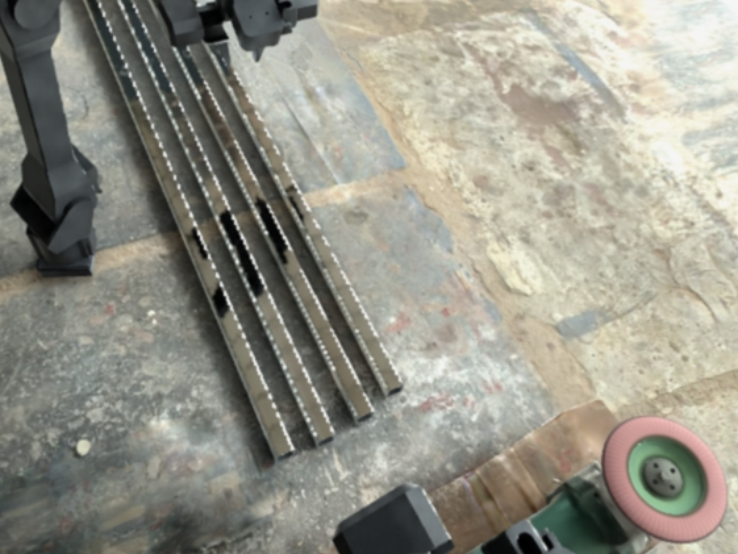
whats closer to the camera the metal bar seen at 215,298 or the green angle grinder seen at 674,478 That would be the green angle grinder.
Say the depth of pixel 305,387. Depth: 78 cm.
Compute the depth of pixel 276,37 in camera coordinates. It's 73 cm away.
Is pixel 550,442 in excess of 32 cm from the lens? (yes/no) Yes
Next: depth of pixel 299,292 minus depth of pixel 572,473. It's 15 cm farther away.
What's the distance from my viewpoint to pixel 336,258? Around 88 cm.
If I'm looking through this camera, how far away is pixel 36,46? Somewhere near 57 cm.
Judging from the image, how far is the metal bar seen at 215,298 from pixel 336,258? About 17 cm apart.
